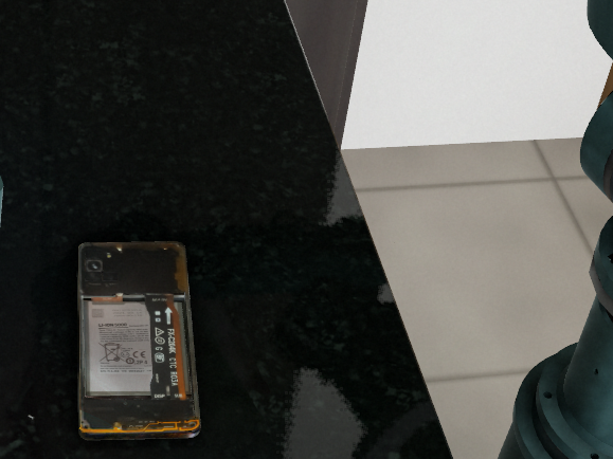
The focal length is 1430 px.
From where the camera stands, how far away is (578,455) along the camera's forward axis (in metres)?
1.019

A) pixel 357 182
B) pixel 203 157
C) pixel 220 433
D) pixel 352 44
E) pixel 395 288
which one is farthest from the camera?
pixel 357 182

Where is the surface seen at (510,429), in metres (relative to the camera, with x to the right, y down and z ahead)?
(0.158, 0.155, 1.104)

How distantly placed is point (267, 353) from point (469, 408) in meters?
1.118

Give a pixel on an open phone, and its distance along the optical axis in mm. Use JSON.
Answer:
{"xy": [167, 273], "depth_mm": 926}

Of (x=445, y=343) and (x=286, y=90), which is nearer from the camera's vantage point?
(x=286, y=90)

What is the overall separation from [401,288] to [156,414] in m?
1.309

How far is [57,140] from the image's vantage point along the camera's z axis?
102.0cm

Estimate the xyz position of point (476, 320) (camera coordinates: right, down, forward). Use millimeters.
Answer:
(250, 134, 2099)

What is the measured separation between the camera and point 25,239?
0.943m

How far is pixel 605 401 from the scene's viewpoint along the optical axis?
3.283ft

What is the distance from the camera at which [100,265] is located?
922mm

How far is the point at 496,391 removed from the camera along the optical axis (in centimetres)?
200.2

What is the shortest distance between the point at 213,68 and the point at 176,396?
33.7 centimetres

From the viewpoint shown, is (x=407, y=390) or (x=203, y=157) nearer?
(x=407, y=390)

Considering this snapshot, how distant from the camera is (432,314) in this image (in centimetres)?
209.7

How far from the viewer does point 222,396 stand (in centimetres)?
86.7

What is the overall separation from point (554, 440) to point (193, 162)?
1.079 ft
